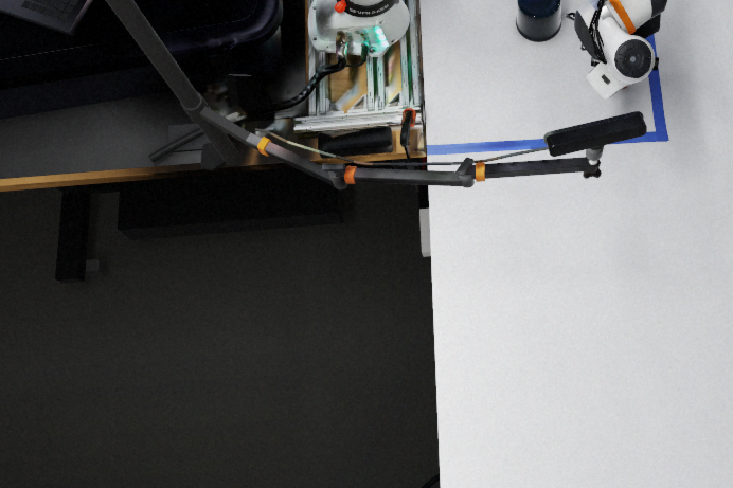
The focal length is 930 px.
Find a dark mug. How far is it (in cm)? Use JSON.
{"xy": [539, 3], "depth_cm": 200.7}
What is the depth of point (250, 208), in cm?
252.2
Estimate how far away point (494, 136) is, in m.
2.006
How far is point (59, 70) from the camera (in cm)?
182.5
